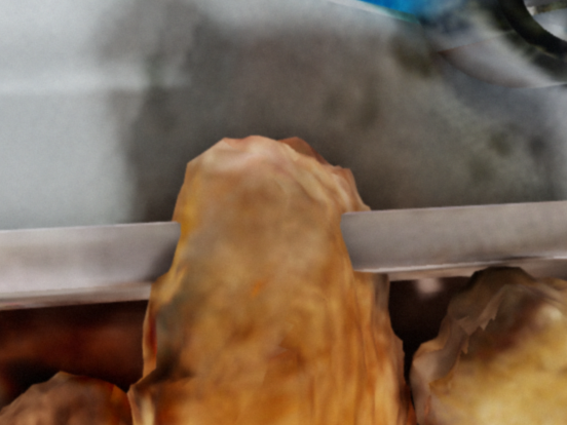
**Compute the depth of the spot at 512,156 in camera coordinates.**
Approximately 18.4 cm.

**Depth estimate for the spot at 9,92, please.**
Approximately 15.9 cm.

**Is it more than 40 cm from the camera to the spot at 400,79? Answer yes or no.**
No.

